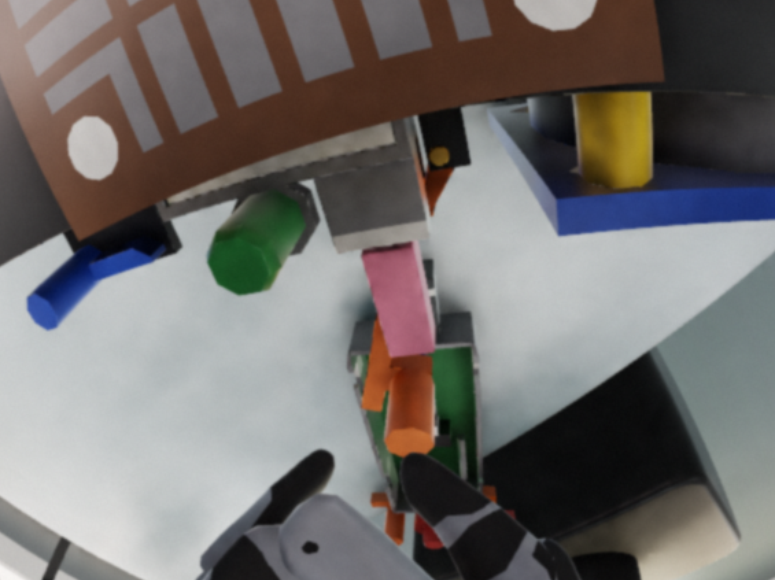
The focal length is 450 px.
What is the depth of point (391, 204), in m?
0.102
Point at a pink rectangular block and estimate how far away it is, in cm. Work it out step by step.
Pixel: (408, 335)
Opposite edges: (375, 305), (429, 294)
Apparent size = √((429 − 375)² + (305 − 294)²) = 55 px
Physical size ≈ 1.6 cm
Depth = focal length × physical size ÷ apparent size = 450 × 1.6 ÷ 55 = 13.1 cm
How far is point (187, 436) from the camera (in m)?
0.341
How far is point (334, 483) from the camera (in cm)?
36.2
